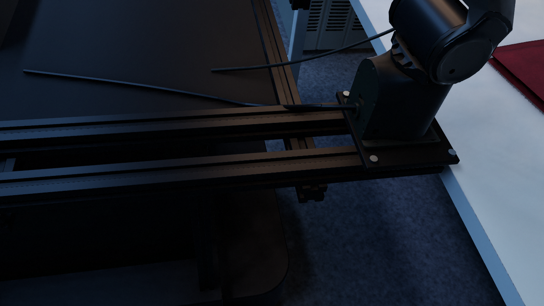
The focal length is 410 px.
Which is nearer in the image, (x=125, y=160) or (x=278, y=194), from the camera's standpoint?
(x=125, y=160)

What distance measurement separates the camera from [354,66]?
1.809 meters

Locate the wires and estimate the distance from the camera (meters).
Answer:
(299, 106), 0.485 meters

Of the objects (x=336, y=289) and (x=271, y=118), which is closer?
(x=271, y=118)

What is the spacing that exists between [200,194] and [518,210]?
347mm

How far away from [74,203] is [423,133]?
1.252 feet

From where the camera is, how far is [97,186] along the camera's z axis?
0.406 meters

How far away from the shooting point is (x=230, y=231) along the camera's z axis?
39.95 inches

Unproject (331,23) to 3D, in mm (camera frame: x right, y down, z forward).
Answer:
(248, -544, 1724)

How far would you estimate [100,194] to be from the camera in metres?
0.422

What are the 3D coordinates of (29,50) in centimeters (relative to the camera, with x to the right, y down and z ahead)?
(-33.1, -14.0, 56.3)

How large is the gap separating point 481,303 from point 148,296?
3.005 feet

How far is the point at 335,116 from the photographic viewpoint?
500mm

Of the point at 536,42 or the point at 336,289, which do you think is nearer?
the point at 536,42

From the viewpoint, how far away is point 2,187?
0.402 metres

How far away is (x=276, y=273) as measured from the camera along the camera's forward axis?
95.6 centimetres

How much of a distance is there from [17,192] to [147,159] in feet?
1.065

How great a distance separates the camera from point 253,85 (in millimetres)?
558
